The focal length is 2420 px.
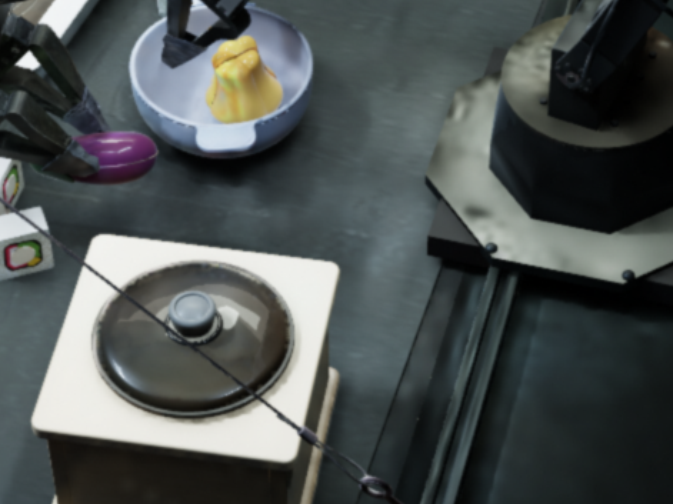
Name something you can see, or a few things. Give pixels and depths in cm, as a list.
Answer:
- yellow toy pepper [226,52]: 161.9 cm

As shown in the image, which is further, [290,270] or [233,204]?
[233,204]

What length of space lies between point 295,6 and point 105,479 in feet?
1.57

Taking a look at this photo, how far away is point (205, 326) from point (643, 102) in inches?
13.37

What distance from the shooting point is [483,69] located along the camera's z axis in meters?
1.70

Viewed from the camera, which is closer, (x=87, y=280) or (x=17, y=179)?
(x=87, y=280)

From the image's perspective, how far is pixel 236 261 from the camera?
1.43 meters

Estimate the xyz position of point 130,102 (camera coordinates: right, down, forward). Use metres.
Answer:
(-0.142, -0.104, 1.676)

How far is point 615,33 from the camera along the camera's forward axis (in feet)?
4.73

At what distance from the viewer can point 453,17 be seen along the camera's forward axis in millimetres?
1731

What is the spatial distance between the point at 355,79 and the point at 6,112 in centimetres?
32.1

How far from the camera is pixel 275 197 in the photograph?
5.297 feet

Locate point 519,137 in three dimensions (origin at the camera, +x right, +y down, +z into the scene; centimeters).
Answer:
(11.6, -7.2, 152.5)

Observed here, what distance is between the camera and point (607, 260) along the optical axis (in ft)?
5.02

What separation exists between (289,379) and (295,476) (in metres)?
0.06

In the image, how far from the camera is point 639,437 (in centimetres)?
147.9

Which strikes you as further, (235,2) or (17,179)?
(17,179)

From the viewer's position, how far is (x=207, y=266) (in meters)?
1.42
